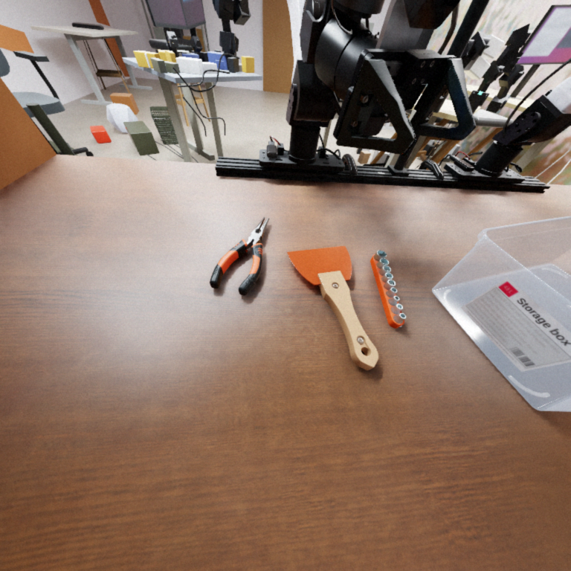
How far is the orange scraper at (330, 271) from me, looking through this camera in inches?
10.7 in
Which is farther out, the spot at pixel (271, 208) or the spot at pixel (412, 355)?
the spot at pixel (271, 208)
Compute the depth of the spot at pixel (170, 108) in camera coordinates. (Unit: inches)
55.7 in
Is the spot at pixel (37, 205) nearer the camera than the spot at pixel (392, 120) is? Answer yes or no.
no
